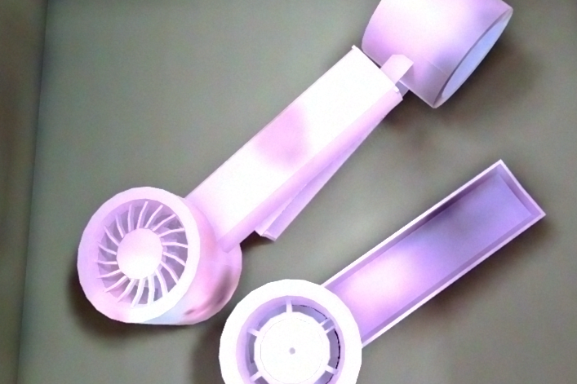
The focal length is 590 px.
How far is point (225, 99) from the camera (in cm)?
33.1
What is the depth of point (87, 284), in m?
0.261
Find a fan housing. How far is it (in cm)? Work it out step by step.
Location: (193, 266)
Edge pixels: (90, 301), (381, 118)
Size in pixels = √((381 - 90)² + (301 - 118)²) = 344 px
Actual size ≈ 15.5 cm
Depth = focal length · actual size / size in pixels = 590 · 15.5 / 344 = 26.6 cm
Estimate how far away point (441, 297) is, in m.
0.302
